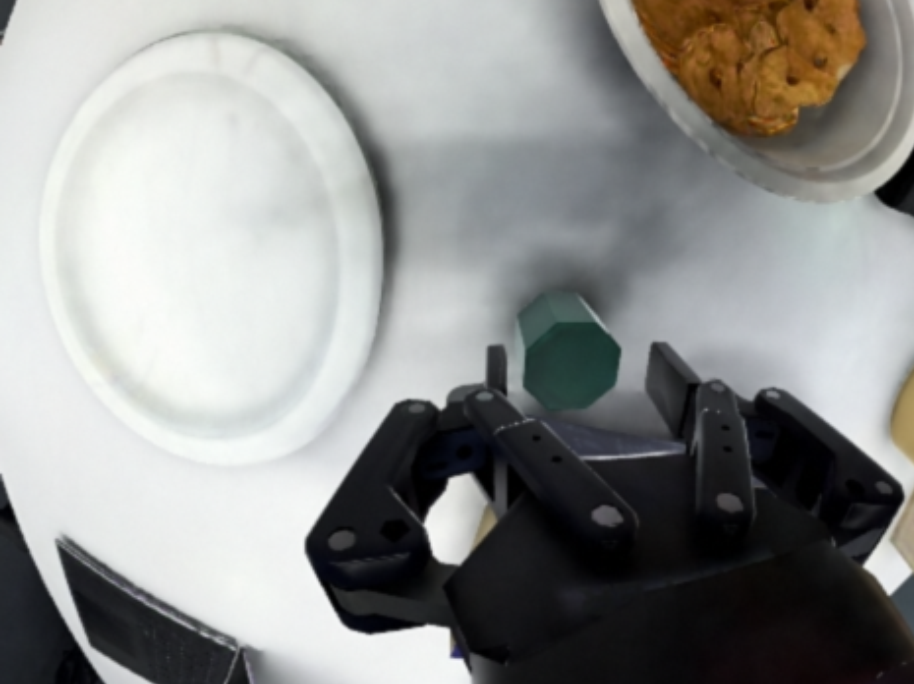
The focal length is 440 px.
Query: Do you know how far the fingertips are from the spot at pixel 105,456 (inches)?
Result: 13.0 inches
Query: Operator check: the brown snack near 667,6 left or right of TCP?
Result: right
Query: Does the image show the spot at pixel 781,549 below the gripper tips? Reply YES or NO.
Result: YES
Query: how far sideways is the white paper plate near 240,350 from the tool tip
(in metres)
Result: 0.161 metres to the left
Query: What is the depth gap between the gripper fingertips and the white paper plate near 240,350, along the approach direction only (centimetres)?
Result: 2.8 centimetres
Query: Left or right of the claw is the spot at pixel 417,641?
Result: left
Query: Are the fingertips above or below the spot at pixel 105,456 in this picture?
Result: above
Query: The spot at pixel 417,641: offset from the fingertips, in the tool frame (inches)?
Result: 4.0 inches to the left, 11.0 inches down, 1.2 inches forward
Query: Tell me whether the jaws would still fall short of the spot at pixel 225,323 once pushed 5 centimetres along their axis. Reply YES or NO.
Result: NO
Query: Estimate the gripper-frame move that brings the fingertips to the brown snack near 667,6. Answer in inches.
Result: 1.3 inches to the right, 5.7 inches up, 0.5 inches forward
